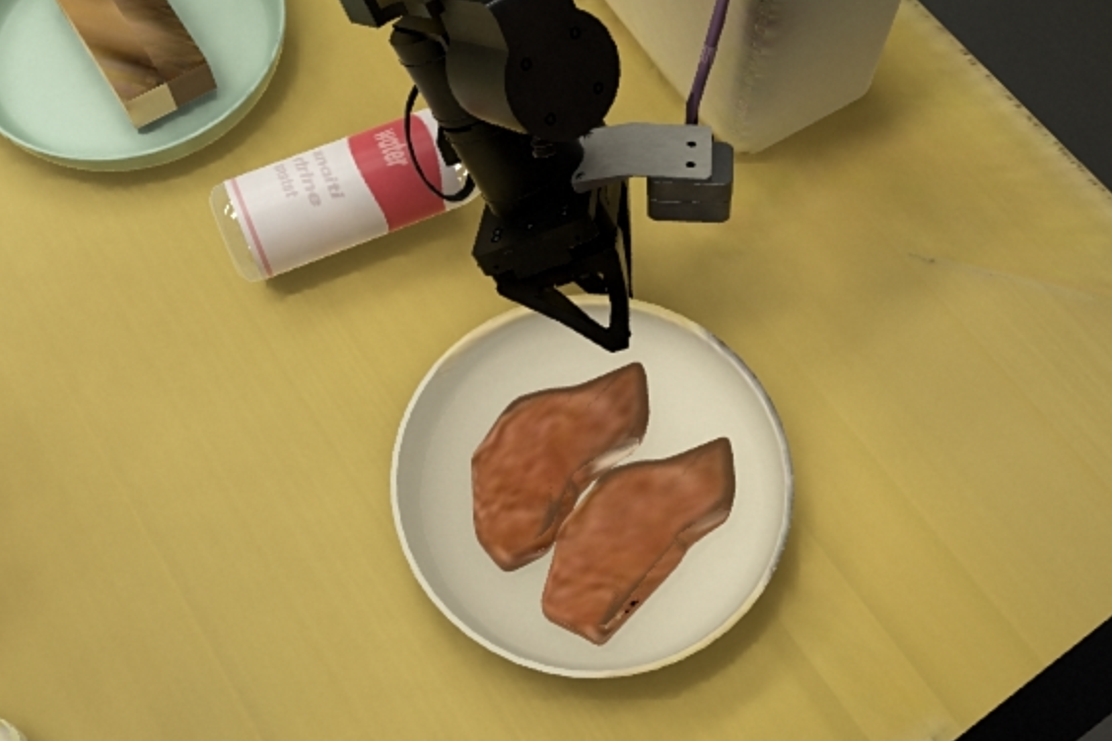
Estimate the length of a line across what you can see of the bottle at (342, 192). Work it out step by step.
Real span ≈ 5.8 cm
Edge pixels: (325, 145), (361, 242)
Span in pixels = √((361 − 325)² + (242 − 145)²) = 103 px
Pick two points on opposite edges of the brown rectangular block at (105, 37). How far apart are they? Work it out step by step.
Real span ≈ 2.9 cm
Edge pixels: (86, 50), (127, 25)
Span in pixels = √((127 − 86)² + (50 − 25)²) = 48 px
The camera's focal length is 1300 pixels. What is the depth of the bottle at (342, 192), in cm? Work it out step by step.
Distance = focal length × real span ÷ span in pixels = 1300 × 5.8 ÷ 103 = 73.2 cm
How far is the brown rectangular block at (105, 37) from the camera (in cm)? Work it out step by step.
Distance = focal length × real span ÷ span in pixels = 1300 × 2.9 ÷ 48 = 78.5 cm
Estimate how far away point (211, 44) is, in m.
0.832
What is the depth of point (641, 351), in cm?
73.0
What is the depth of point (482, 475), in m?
0.680
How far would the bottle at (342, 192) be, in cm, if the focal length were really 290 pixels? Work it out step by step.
Distance = focal length × real span ÷ span in pixels = 290 × 5.8 ÷ 103 = 16.3 cm
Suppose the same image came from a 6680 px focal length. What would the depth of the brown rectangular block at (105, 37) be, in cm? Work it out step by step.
Distance = focal length × real span ÷ span in pixels = 6680 × 2.9 ÷ 48 = 403.6 cm
